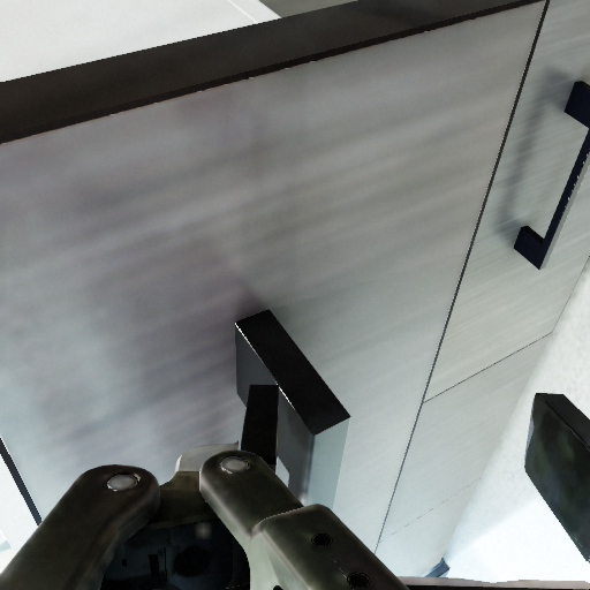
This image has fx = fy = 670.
3D distance between the flat panel at <429, 531> and the spot at pixel <182, 416> - 140.7 cm
the spot at pixel <182, 416> depth (from camera) - 20.0 cm
camera depth of the flat panel at <429, 531> - 147.9 cm
d_depth(the spot at pixel <116, 5>, the spot at pixel <48, 573>) - 12.8 cm
